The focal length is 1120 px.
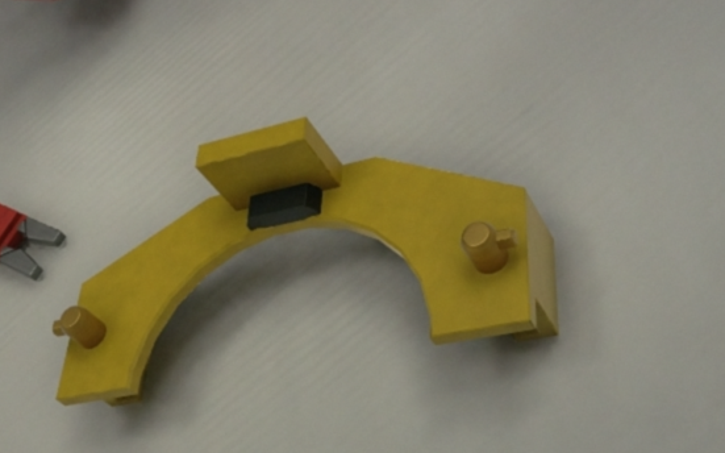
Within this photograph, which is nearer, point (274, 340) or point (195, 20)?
point (274, 340)

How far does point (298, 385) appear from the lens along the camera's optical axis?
10.80 inches

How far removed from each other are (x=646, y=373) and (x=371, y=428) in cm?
6.3

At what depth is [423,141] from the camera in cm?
30.0

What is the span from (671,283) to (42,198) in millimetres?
206

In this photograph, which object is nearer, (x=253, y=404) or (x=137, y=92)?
(x=253, y=404)

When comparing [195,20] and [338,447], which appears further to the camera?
[195,20]

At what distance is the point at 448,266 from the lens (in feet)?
0.806

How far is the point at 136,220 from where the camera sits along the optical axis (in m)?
0.333

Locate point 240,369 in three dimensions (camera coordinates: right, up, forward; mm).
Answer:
(-31, -37, 285)

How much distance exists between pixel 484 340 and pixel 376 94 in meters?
0.090

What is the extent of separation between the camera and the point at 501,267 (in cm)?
23.9

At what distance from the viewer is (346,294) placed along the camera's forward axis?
28.3cm

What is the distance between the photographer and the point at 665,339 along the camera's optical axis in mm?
240

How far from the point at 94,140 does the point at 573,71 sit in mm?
160

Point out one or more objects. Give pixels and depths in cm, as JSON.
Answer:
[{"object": "clip", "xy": [3, 236], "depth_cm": 34.3}, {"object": "yellow half-ring bracket", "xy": [471, 235], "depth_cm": 23.5}]

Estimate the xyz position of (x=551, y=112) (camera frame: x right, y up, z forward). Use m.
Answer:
(0.048, 0.029, 0.287)

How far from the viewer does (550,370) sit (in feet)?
0.811
